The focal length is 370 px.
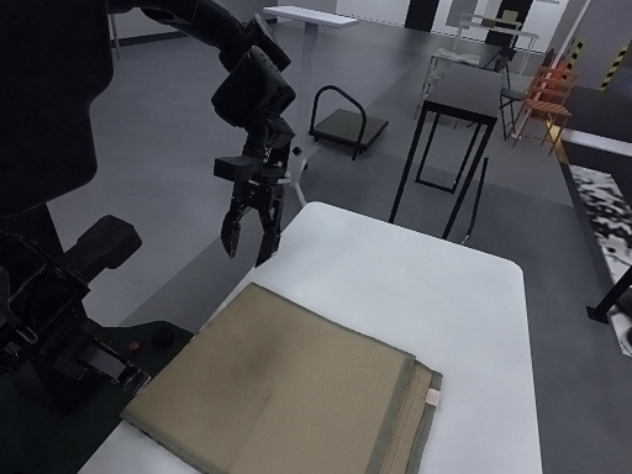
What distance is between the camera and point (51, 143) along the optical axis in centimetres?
52.5

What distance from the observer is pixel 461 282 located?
2.926 ft

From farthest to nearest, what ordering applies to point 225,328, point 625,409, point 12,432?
1. point 625,409
2. point 12,432
3. point 225,328

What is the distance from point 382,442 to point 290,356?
0.658 feet

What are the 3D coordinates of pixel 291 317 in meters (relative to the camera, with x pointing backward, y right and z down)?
(-0.735, -0.047, 0.158)

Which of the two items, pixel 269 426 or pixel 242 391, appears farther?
pixel 242 391

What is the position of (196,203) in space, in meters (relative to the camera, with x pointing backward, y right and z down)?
(-2.437, -0.774, -0.221)

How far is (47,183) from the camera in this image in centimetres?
54.4

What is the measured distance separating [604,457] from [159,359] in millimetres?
1659

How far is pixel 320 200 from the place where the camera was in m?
2.665

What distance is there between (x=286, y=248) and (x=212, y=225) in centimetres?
146.4

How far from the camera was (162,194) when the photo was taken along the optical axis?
246.6 cm

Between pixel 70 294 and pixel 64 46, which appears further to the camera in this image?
pixel 64 46

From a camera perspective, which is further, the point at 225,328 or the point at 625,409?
the point at 625,409

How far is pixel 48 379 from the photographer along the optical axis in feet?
2.914

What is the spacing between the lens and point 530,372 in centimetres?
70.6

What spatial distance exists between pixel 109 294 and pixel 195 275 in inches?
15.42

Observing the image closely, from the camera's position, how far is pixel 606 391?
166.5 centimetres

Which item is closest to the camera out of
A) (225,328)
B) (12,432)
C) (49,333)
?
(49,333)

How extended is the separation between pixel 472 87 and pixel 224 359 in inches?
79.24

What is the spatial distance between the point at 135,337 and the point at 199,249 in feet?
2.993

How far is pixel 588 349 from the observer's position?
1852mm

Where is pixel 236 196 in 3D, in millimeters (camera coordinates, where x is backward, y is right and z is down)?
(-689, -146, -74)
